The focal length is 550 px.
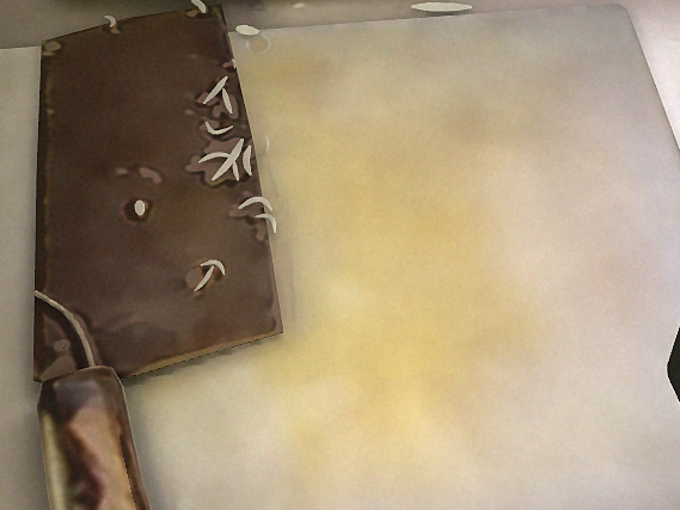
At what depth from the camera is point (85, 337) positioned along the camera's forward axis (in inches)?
9.85

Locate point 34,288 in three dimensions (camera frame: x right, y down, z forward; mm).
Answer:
(-150, 16, 269)

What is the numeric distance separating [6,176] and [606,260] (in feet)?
1.03

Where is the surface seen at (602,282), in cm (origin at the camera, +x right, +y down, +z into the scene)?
(13.1, 1.4, 27.4)

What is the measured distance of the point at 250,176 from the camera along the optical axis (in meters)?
0.29

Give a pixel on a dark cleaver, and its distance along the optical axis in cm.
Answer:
(157, 229), 27.4 cm

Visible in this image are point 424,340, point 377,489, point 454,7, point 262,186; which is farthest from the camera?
point 454,7

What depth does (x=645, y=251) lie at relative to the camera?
28.0 cm

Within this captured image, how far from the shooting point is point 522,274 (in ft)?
0.90

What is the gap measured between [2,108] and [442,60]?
0.25 m

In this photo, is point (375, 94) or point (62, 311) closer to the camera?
point (62, 311)

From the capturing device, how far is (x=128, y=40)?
1.034 ft

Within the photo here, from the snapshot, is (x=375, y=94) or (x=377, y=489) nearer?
(x=377, y=489)

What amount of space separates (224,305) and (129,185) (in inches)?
3.21

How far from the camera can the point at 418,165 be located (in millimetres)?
294

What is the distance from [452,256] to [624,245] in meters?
0.09

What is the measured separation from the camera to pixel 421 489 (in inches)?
9.54

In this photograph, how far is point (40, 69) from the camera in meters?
0.31
